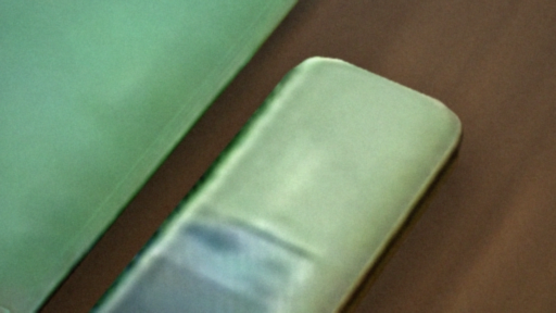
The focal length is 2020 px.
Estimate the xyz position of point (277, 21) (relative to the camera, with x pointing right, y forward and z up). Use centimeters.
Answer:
(0.0, 69.2, 4.6)

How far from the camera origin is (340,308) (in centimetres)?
60.4

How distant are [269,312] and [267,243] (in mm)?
26

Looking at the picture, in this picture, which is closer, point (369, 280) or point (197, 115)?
point (369, 280)

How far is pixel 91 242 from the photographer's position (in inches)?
24.89

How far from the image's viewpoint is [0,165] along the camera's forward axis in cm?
63.9

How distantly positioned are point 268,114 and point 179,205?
0.150 ft

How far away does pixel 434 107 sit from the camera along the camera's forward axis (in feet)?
2.134

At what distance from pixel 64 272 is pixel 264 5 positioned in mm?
122

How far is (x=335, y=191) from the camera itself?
2.061 feet

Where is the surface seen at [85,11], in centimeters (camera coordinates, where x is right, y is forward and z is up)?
(-6.5, 68.0, 4.9)

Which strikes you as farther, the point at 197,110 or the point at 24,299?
the point at 197,110

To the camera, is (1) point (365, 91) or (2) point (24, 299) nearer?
(2) point (24, 299)

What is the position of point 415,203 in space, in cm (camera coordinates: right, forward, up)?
(4.3, 63.0, -1.5)

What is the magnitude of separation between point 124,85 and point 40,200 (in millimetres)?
53

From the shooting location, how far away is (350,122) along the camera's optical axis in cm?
64.7

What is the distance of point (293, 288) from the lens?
60.5 cm

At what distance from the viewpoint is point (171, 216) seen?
2.046 feet

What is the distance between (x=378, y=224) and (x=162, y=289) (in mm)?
70

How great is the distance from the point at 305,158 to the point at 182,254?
0.053 m

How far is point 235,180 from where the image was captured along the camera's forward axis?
2.072 feet
